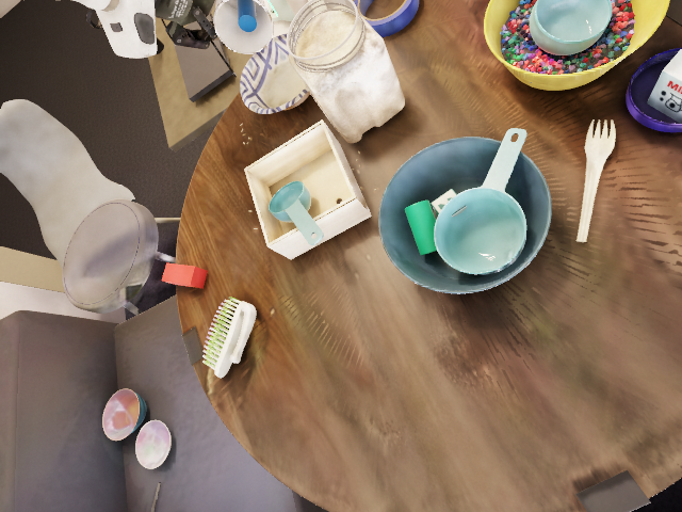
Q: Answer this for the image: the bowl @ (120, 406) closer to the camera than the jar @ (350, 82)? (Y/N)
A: N.
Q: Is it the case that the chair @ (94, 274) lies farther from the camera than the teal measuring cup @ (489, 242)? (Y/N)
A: Y.
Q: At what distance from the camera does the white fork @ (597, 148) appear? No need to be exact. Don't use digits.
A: Forty-two centimetres.
